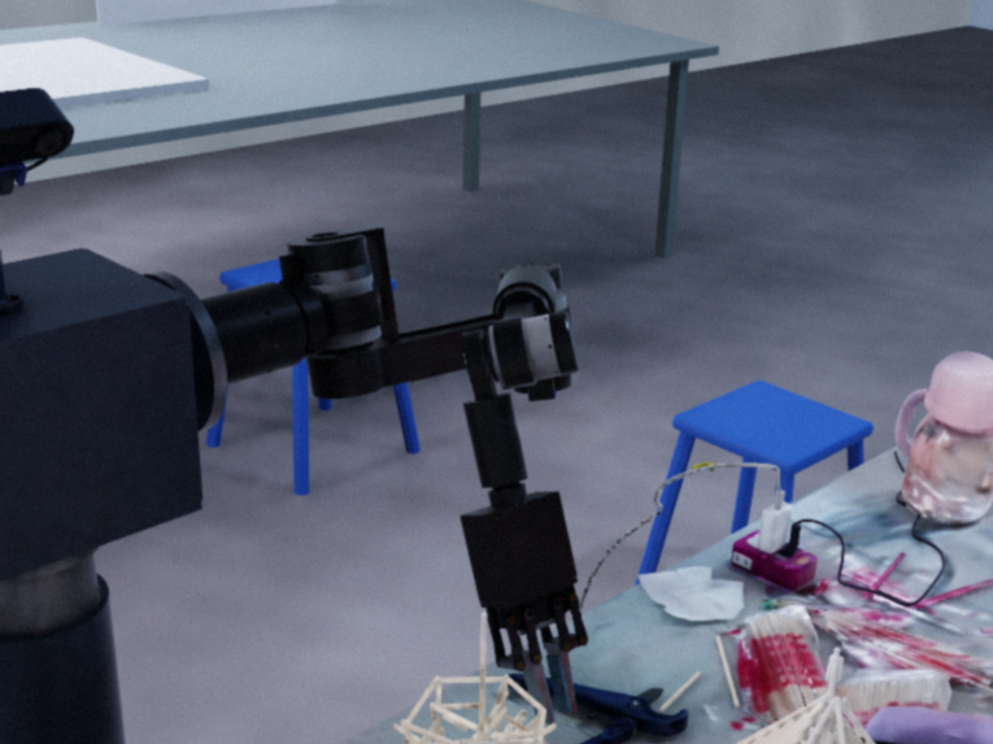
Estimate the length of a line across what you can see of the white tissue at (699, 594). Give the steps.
Physical size ≈ 11.5 cm
Endpoints: (648, 594), (742, 594)
Size in pixels = 742 − 648 = 94 px
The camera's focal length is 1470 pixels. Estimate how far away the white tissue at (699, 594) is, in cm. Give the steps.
Distance = focal length × physical size ÷ size in pixels = 1470 × 11.5 ÷ 94 = 179.8 cm
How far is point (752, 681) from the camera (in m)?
1.614
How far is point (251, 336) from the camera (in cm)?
151.0
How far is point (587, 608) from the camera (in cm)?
314.0
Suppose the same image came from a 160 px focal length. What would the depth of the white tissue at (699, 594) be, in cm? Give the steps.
Distance = focal length × physical size ÷ size in pixels = 160 × 11.5 ÷ 94 = 19.6 cm
